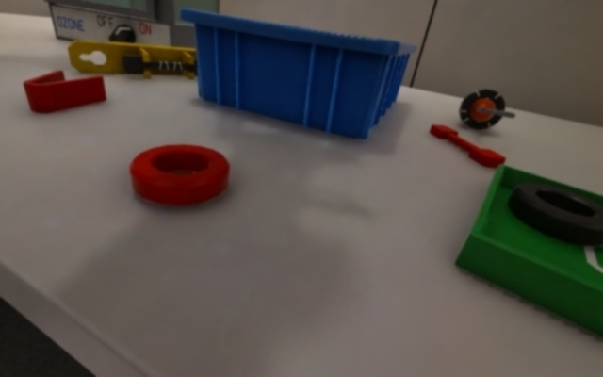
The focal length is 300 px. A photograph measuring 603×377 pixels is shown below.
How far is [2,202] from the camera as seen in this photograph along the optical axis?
0.112 m

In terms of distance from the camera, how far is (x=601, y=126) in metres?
0.484

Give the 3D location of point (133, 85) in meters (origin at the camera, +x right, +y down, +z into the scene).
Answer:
(-0.166, -0.102, 0.293)

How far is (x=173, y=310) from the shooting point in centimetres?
8.2

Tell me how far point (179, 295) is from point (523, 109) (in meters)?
0.631

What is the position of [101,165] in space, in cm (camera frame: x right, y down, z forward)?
(-9.8, -1.1, 14.6)

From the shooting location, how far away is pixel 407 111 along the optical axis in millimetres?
369

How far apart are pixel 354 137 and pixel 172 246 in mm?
171

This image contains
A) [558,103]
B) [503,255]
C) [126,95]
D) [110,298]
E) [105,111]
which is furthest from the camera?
[558,103]

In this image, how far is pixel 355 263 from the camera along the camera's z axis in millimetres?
109

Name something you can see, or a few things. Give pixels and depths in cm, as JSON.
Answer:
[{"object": "red dumbbell-shaped bar", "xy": [479, 156], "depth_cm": 22.8}, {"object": "orange cylinder", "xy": [486, 105], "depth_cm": 30.7}, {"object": "red ring", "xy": [153, 165], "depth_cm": 13.3}, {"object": "black ring", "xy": [541, 207], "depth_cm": 13.7}, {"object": "blue box", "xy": [329, 102], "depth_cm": 23.0}]

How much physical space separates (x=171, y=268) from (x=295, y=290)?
0.040 metres

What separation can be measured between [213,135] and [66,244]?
12.1 cm

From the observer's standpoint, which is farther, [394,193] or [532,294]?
[394,193]

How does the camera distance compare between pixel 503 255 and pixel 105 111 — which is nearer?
pixel 503 255

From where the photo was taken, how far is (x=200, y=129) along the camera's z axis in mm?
210

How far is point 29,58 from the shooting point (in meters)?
0.331

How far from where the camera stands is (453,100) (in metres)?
0.510
